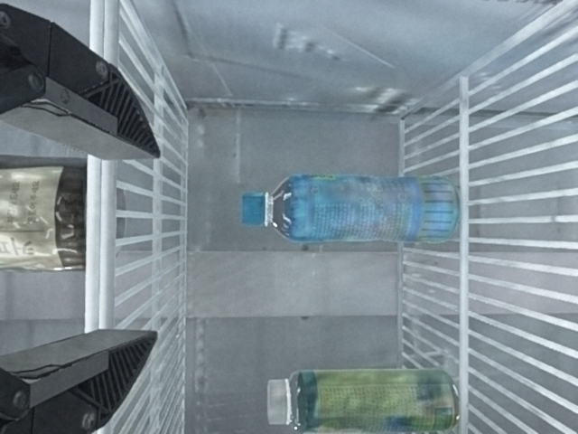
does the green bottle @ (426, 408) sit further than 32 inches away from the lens No.
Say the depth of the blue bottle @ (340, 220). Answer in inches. About 15.4 inches.
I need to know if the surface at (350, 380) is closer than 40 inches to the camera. Yes.
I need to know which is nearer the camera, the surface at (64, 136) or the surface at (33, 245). The surface at (64, 136).
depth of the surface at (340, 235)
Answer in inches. About 15.8 inches.
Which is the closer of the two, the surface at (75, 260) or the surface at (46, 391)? The surface at (46, 391).
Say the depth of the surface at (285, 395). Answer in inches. About 15.6 inches.
